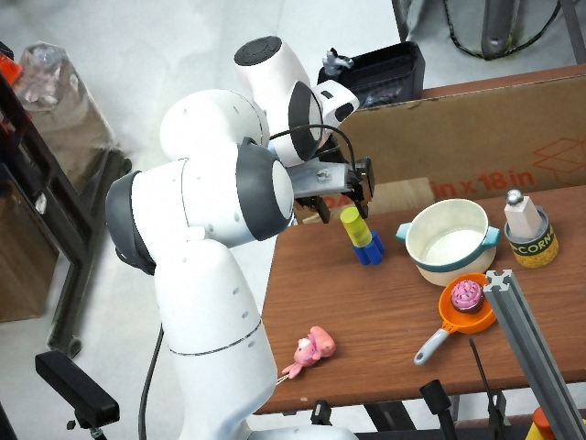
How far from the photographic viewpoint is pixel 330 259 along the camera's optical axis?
303.2 centimetres

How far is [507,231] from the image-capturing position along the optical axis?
2.867 m

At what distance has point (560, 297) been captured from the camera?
282.0 centimetres

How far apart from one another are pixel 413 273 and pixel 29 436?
1386mm

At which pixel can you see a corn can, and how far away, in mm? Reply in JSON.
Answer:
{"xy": [526, 253], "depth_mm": 2849}

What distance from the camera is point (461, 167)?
118.48 inches

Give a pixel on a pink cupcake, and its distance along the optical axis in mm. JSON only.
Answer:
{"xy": [471, 302], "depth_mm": 2816}

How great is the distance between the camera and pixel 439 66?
437.6cm

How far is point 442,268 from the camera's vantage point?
2864 mm

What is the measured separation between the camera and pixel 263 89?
8.713ft

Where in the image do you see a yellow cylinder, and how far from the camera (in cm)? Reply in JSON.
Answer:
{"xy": [358, 234], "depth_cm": 294.7}

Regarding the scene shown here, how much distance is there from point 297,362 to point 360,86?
2.150 feet

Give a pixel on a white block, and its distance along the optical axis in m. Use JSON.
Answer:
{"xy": [523, 216], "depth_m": 2.811}

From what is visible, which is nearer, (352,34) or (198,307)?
(198,307)

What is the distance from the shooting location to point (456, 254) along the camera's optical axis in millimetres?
2941

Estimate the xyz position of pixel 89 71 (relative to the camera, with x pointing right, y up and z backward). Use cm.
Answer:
(-48.8, 35.4, -481.5)

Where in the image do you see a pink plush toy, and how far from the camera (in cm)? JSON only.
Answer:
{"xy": [316, 345], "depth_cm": 289.5}

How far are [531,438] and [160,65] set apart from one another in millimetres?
2257

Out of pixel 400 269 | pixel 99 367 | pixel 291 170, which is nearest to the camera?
pixel 291 170

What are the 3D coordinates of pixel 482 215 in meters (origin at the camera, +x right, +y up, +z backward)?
(0.274, 0.006, -2.917)

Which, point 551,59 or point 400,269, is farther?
point 551,59

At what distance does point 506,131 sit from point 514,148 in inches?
1.23
